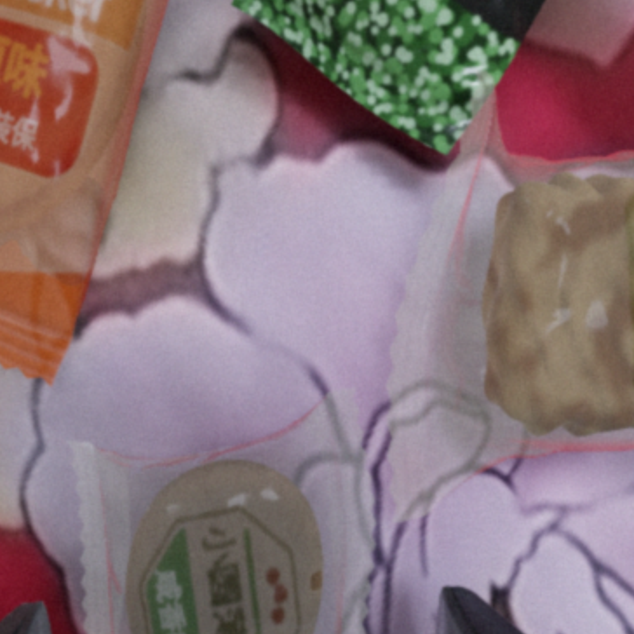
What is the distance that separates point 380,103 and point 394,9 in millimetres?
14

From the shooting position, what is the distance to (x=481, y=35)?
110 mm

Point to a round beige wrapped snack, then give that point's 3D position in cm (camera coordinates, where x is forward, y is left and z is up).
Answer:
(232, 579), at (10.1, 1.2, -3.7)

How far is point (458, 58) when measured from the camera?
111 millimetres

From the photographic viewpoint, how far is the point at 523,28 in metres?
0.112

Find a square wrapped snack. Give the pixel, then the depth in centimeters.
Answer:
(535,366), 9.9 centimeters

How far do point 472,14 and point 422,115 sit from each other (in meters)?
0.016

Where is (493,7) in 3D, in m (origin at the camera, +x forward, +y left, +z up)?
(0.109, -0.026, 0.047)

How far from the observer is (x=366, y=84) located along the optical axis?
0.116m

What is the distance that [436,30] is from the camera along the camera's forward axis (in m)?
0.110

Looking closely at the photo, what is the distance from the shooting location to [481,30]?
110mm

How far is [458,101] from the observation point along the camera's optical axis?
0.369 ft

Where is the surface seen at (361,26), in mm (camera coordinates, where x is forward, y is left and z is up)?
(113, -7, 46)

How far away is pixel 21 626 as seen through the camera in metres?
0.084

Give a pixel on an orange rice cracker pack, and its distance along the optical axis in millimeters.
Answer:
(7, 199), 97 millimeters
